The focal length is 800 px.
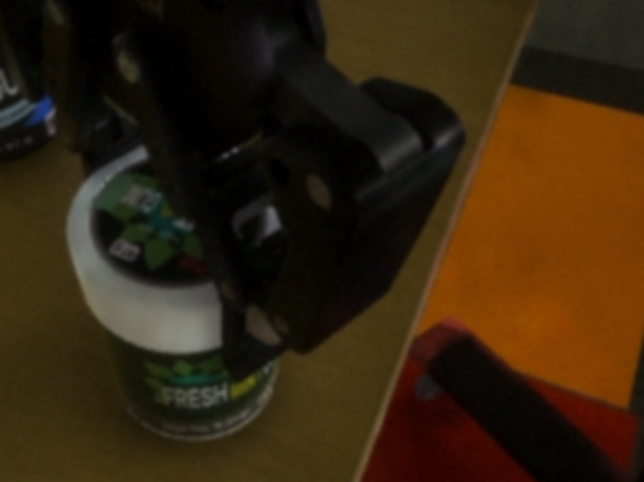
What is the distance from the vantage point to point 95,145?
0.216 m

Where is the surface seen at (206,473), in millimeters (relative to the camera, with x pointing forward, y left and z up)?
(254, 38, -76)

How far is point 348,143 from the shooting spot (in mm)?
129

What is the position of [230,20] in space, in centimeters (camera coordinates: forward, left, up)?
(13.1, 1.5, 3.6)

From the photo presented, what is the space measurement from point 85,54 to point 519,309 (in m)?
1.127

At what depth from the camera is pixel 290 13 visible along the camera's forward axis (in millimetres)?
142

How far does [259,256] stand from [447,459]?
3.112 feet

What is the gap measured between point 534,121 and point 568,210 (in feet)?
0.717

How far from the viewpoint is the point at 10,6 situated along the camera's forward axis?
0.657 feet

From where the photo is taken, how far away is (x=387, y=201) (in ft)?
0.427

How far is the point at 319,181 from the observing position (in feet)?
0.421

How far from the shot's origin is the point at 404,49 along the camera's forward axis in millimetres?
406

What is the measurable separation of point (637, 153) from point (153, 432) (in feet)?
4.472

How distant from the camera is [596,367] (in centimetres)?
117.8

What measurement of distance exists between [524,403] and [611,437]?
17.2 cm

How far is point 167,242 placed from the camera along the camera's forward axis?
20.5 centimetres

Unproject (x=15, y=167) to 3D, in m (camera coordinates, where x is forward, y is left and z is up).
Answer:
(0.341, 0.136, 0.033)
